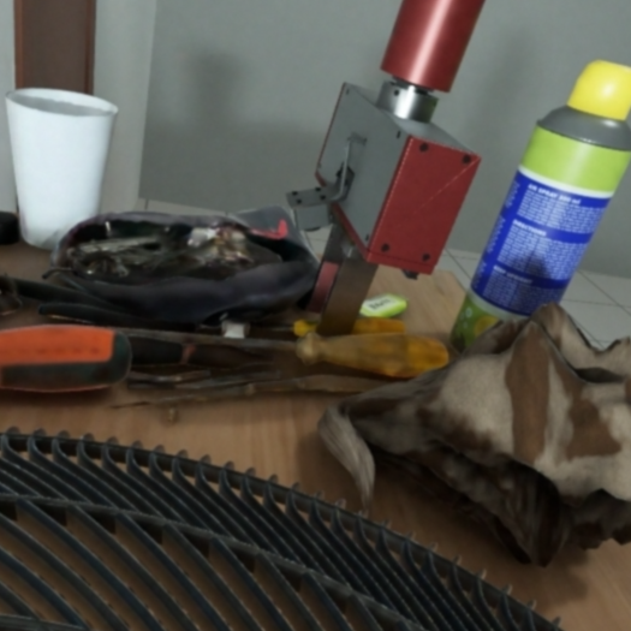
**Question:** Estimate how far the surface at (106, 138) lies from the crumpled cloth rag @ (525, 412) in the physical scene. A rough figure will do.
**Answer:** 37 cm

**Question:** Work out how far the dark purple pouch @ (255, 295) is from the camera's viewpoint. A rough figure will do.
**Answer:** 43 cm

**Question:** Which one is more distant from the lens: the crumpled cloth rag @ (525, 412) or the black fan @ (113, 499)?
**Answer:** the crumpled cloth rag

**Question:** How far away from the viewer does the long screwdriver @ (417, 349) sit? A rough figure will do.
**Answer:** 44 cm

**Question:** How far does the long screwdriver @ (417, 349) sit from the black fan @ (113, 499)? A rough figure will do.
**Answer:** 28 cm

**Question:** The surface at (134, 57) and the white tall cup @ (52, 192): which of them is farther from the lens?
**Answer:** the surface at (134, 57)

